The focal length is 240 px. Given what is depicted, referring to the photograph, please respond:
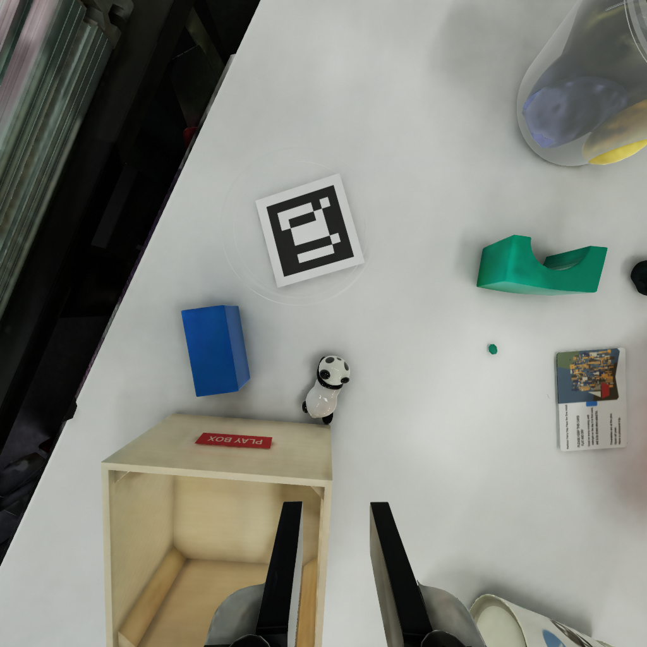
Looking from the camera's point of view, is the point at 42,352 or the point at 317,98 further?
the point at 42,352

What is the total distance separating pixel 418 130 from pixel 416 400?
20.9 cm

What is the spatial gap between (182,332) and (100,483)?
0.488 feet

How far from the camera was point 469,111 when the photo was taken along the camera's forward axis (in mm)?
178

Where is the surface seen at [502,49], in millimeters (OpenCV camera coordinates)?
(131, -201, 174)

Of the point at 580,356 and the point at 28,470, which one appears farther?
the point at 28,470

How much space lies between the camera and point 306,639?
0.503ft

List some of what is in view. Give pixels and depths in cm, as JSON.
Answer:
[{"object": "printed paper card", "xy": [580, 390], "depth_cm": 19.0}, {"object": "green arch block", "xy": [570, 275], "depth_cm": 15.6}, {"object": "square marker", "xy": [308, 234], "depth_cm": 18.2}, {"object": "toy panda", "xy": [325, 383], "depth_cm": 17.6}, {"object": "blue block", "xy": [218, 369], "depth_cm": 16.3}]

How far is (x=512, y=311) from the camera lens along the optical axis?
0.617 feet

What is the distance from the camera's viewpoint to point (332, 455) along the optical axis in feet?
0.650

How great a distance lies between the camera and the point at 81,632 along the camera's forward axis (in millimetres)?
212

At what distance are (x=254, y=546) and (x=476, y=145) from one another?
0.367 m

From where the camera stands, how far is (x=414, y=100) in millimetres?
177

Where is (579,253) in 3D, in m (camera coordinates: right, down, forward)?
(0.172, -0.048, 0.160)

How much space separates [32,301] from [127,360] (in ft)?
0.348

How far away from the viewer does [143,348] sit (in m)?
0.193

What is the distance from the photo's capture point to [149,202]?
0.735m

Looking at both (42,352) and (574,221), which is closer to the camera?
(574,221)
